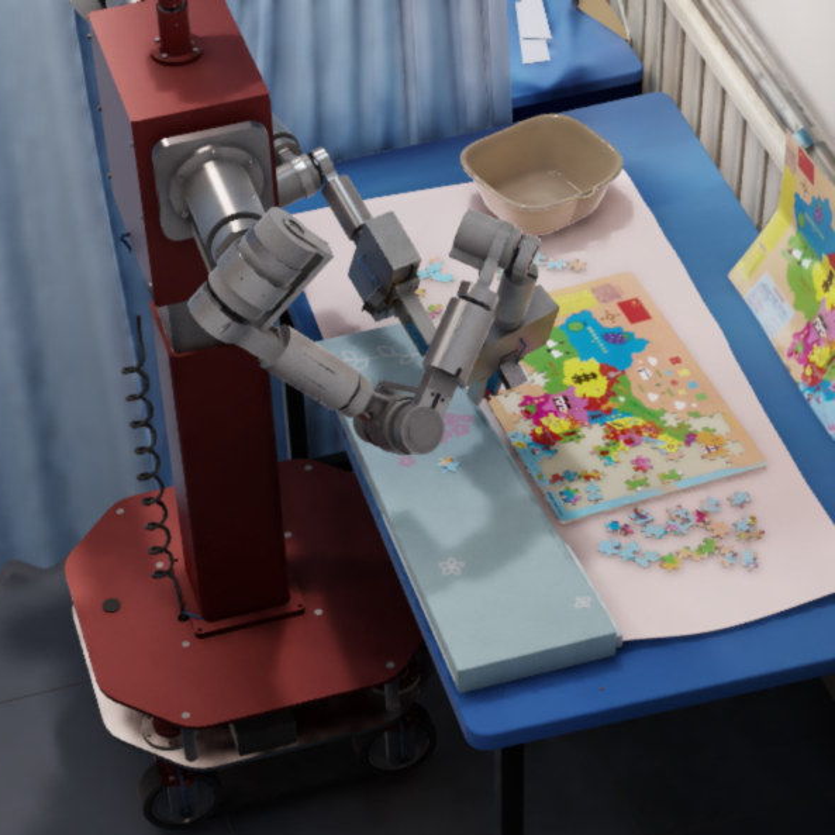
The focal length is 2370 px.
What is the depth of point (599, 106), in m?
3.775
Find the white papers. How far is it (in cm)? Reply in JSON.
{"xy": [532, 34], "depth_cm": 391.6}
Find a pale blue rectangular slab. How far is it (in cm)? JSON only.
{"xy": [530, 603], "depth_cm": 294.8}
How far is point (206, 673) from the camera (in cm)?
352.4
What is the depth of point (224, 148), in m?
2.876
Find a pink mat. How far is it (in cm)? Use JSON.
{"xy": [682, 592], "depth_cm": 300.2}
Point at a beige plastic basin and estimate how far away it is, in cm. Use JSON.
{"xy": [534, 178], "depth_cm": 363.9}
